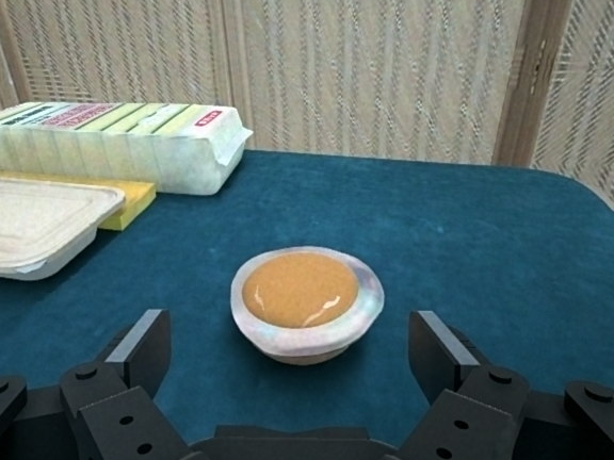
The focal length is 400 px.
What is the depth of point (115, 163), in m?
0.423
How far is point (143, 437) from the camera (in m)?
0.069
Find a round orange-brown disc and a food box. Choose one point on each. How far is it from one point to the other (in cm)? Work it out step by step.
Round orange-brown disc: at (267, 296), depth ≈ 21.7 cm
Food box: at (13, 242), depth ≈ 30.0 cm
Difference across the image ≈ 19.5 cm
Depth difference = 30.0 − 21.7 = 8.3 cm
Distance = √(difference across the image² + depth difference²) = √(19.5² + 8.3²) = 21.2 cm
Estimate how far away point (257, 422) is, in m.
0.196
